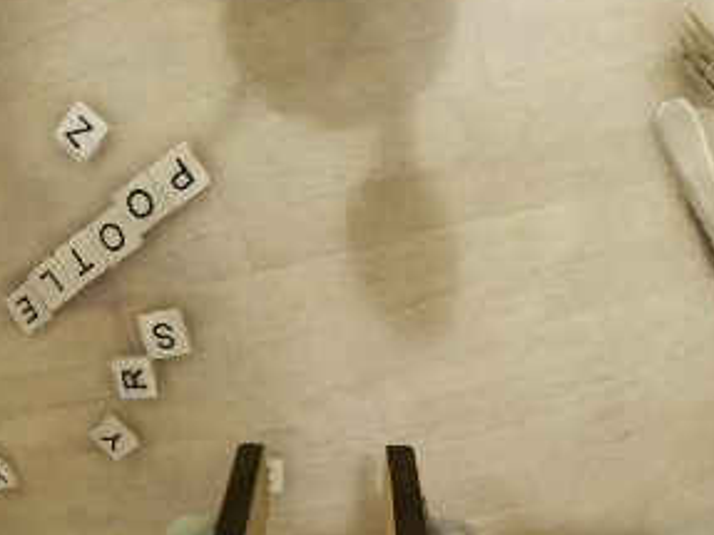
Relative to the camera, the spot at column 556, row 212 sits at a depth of 0.213 metres.
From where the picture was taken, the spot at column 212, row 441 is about 0.241 metres away.
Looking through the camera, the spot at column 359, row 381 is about 0.232 metres away.
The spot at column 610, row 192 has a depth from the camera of 0.210 metres.
